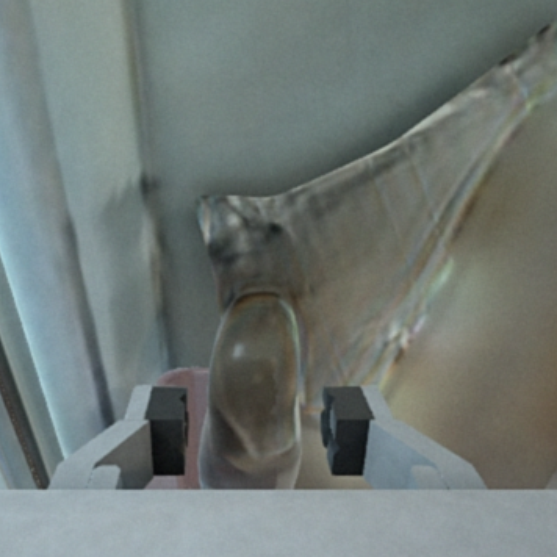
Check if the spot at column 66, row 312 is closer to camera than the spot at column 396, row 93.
Yes

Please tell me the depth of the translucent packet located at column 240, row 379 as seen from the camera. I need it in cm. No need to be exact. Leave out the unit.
14

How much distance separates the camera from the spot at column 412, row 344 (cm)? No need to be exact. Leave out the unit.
16

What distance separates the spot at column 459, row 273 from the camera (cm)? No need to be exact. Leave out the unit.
16

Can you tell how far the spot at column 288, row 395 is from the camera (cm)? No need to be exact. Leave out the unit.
14

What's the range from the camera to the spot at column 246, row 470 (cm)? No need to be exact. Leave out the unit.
15

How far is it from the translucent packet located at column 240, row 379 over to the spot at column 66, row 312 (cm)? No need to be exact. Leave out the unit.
5

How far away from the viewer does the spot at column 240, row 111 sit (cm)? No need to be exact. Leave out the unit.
16

